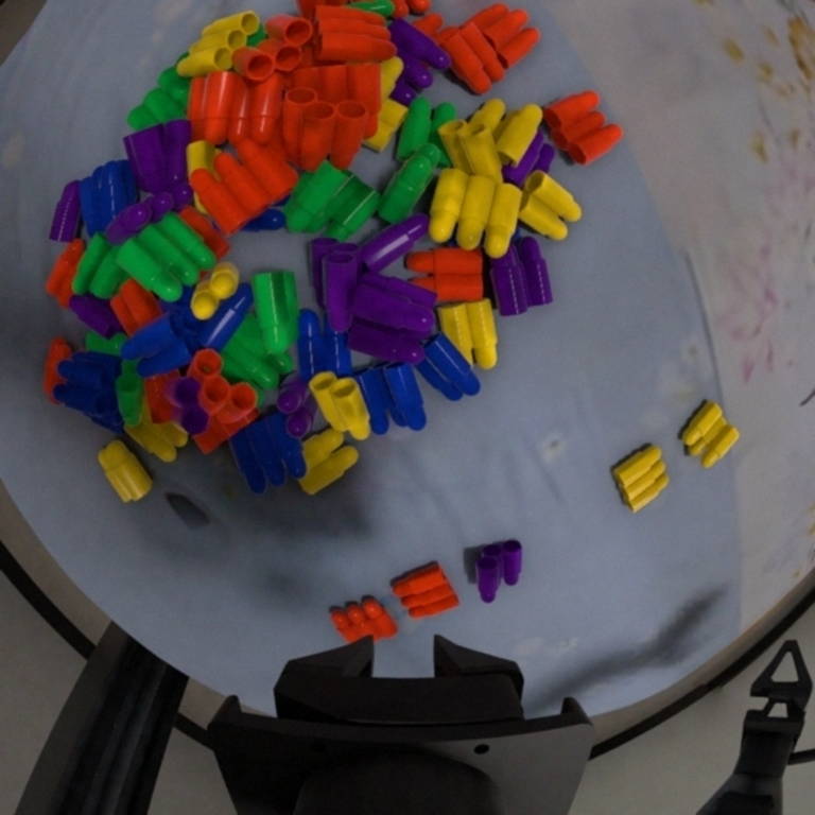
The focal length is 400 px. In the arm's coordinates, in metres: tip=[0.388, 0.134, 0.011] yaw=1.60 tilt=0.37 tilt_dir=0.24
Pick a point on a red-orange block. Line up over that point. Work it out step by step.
Red-orange block: pixel (467, 283)
Where the gripper would land: (393, 534)
Offset right in the picture ~ 0.040 m
Offset up in the picture ~ 0.162 m
Picture right, in the arm's axes = (cos(yaw), sin(yaw)) = (cos(1.60), sin(1.60)) = (-0.029, 1.000)
Picture up, in the arm's axes = (-sin(yaw), cos(yaw)) = (-1.000, -0.029)
Move = offset right * picture right + offset up * picture up = 0.040 * (-0.029, 1.000) + 0.162 * (-1.000, -0.029) = (-0.163, 0.035) m
New position = tip + move = (0.388, 0.134) + (-0.163, 0.035) = (0.225, 0.169) m
Distance to move = sqrt((-0.163)**2 + 0.035**2) = 0.167 m
Lined up to begin with (within 0.02 m)? 0.167 >= 0.02, so no
